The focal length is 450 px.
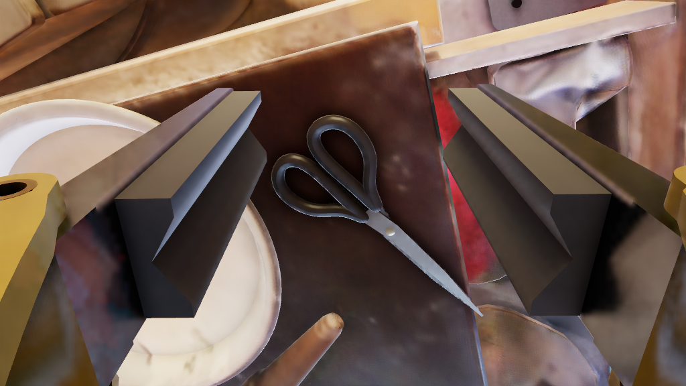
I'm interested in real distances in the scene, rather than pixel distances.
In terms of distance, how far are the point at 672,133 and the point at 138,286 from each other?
36.9 centimetres

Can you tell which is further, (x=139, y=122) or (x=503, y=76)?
(x=503, y=76)

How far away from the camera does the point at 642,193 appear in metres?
0.056

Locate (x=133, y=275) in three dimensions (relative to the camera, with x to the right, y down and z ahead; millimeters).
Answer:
(-30, 12, 64)

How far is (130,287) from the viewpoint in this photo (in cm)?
6.3

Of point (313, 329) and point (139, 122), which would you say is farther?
point (313, 329)

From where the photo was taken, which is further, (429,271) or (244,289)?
(429,271)

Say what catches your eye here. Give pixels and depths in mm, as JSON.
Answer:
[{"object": "wooden rolling pin", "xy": [297, 366], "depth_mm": 331}, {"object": "scissors", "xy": [348, 202], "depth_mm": 296}]

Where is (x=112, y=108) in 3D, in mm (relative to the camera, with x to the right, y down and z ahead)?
(-115, -42, 223)

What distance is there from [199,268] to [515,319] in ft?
1.459

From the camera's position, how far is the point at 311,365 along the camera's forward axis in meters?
0.333

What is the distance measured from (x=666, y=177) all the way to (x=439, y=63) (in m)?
0.194

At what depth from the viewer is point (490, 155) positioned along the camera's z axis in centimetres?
9.3

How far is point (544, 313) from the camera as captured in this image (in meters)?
0.066

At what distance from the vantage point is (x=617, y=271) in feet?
0.187

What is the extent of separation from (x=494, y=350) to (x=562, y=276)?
17.86 inches

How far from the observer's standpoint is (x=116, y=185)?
0.061 metres

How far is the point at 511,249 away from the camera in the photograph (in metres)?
0.076
